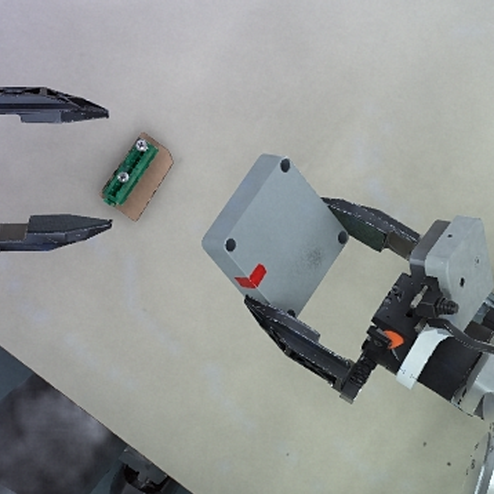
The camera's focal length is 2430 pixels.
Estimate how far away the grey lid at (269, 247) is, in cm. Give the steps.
True size ≈ 7.8 cm
Opposite edges: (240, 291), (312, 187)
Size in pixels = sqrt((312 - 240)^2 + (291 - 187)^2) = 126 px
Depth = focal length * true size / size in pixels = 2430 * 7.8 / 126 = 150.4 cm
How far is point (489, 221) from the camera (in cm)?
163.3
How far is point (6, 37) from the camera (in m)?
1.68
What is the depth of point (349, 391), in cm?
147.1
